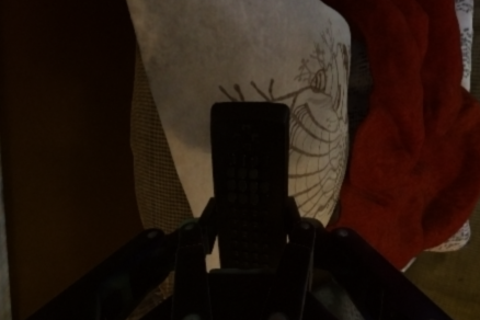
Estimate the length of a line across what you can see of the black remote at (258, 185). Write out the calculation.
Physical size ≈ 5.2 cm
Edge pixels: (213, 185), (288, 185)
Apparent size = 288 - 213 = 75 px
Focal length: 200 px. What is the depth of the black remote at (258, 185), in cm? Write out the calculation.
Distance from the camera = focal length × physical size / apparent size = 200 × 5.2 / 75 = 13.9 cm
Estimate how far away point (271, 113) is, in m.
0.127
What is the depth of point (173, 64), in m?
0.176
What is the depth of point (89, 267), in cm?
53.1
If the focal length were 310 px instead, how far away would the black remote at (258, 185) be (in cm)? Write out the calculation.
Distance from the camera = focal length × physical size / apparent size = 310 × 5.2 / 75 = 21.5 cm
